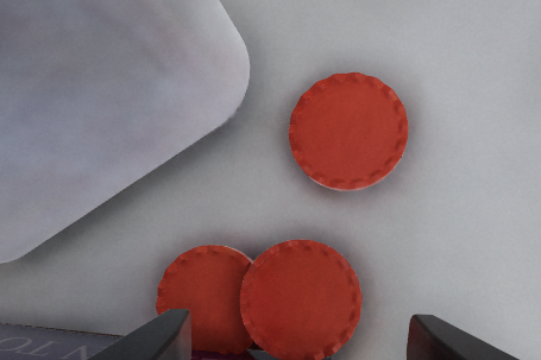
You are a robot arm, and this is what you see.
Do the fingers need to come up or go down in the wrist cam's view to aim at pixel (213, 55)? Up
How far ahead along the tool axis is the red chip near (288, 295) from the TCP, in meters? Round it. Approx. 0.03 m
From where this photo was taken, how far away is pixel (319, 237), in meters? Round it. Approx. 0.15 m
how far do the fingers have to go forward to get to pixel (213, 55)
[meters] Round it. Approx. 0.02 m
Where does pixel (213, 55) sit laterally compared with the fingertips, in meters? Round it. Left by 0.02 m
